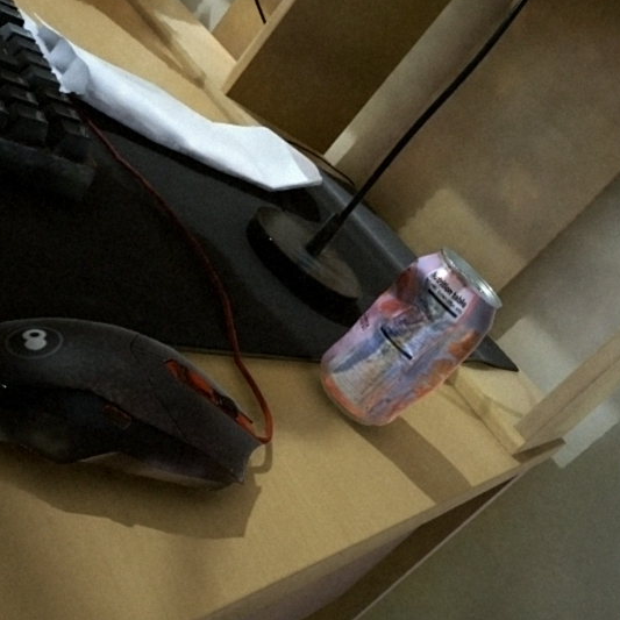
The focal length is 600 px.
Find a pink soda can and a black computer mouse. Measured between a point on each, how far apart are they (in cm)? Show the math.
Pink soda can: at (417, 347), depth ≈ 37.5 cm
Black computer mouse: at (71, 419), depth ≈ 19.9 cm
Gap in the image plane ≈ 12.8 cm
Depth gap = 37.5 - 19.9 = 17.6 cm
Total distance = √(gap in the image plane² + depth gap²) = √(12.8² + 17.6²) = 21.8 cm
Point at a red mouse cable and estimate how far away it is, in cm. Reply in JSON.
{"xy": [226, 307], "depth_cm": 37.5}
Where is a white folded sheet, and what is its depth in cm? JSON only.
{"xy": [262, 147], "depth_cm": 67.7}
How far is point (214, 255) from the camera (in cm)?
43.6
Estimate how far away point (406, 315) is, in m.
0.378
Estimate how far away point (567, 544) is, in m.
0.809
